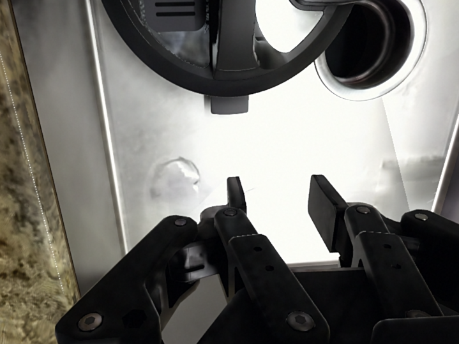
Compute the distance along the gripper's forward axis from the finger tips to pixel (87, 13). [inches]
7.3 inches
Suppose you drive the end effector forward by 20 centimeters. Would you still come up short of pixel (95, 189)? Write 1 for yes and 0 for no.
0
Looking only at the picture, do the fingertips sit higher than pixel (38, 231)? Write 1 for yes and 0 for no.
1
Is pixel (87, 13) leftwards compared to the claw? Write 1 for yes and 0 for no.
1
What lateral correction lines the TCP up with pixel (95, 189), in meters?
left by 0.141 meters
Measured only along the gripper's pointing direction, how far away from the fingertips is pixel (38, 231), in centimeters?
3.4 centimeters
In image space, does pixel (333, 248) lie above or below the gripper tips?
below
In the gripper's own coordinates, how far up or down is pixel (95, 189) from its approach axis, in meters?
down by 0.059 meters
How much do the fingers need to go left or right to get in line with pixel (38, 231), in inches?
left by 5.7 inches
